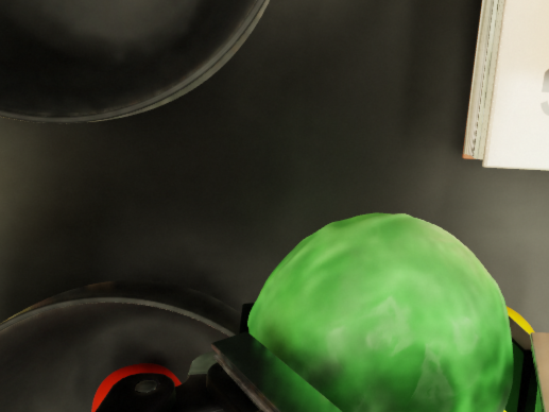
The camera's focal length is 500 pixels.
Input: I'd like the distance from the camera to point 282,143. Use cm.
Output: 24.9 cm
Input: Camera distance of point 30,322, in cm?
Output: 22.6 cm
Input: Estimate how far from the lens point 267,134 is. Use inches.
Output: 9.8 in
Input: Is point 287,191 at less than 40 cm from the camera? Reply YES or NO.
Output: YES
